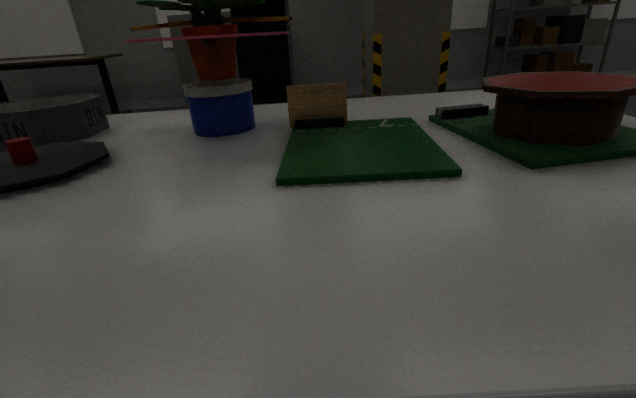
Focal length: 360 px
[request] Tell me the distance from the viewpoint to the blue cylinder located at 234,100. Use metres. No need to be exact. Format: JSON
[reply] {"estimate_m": 0.46}
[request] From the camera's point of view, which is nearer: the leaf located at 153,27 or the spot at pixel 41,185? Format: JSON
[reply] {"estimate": "spot at pixel 41,185"}
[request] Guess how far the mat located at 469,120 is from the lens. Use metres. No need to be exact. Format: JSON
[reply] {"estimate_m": 0.44}
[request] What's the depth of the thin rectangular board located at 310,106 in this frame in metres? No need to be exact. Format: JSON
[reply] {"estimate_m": 0.45}
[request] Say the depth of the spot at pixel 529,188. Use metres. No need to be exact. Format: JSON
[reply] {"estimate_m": 0.27}
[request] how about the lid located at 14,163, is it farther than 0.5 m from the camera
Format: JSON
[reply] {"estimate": false}
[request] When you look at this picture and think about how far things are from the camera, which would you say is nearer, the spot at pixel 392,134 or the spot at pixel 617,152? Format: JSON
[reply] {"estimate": "spot at pixel 617,152"}
